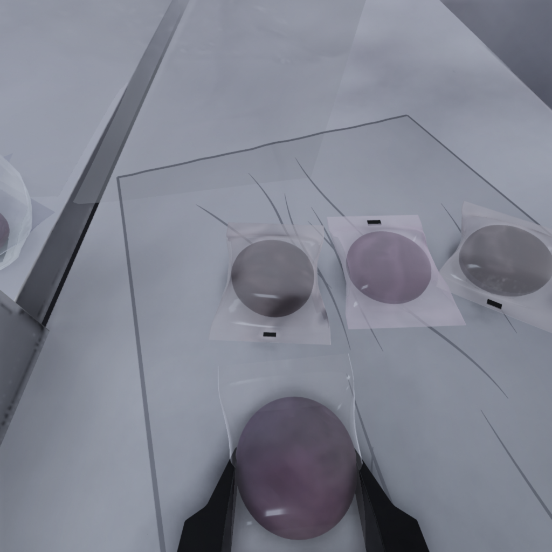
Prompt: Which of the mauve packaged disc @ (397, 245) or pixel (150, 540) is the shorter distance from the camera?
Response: pixel (150, 540)

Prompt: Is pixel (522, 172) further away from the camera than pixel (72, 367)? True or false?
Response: true

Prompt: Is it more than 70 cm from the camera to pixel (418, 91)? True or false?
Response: false

